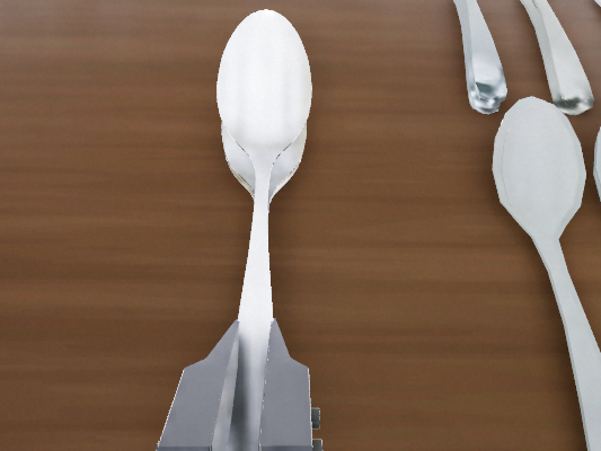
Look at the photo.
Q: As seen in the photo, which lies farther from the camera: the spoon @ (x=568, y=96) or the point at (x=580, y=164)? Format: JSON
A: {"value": "spoon @ (x=568, y=96)"}
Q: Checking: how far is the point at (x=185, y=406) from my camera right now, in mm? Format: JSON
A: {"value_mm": 102}
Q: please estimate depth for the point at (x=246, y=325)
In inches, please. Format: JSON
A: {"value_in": 5.7}
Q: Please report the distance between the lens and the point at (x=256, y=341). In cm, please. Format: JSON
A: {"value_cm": 14.2}
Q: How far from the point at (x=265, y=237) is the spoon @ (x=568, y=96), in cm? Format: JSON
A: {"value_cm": 21.1}
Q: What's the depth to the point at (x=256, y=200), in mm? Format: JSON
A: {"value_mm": 167}
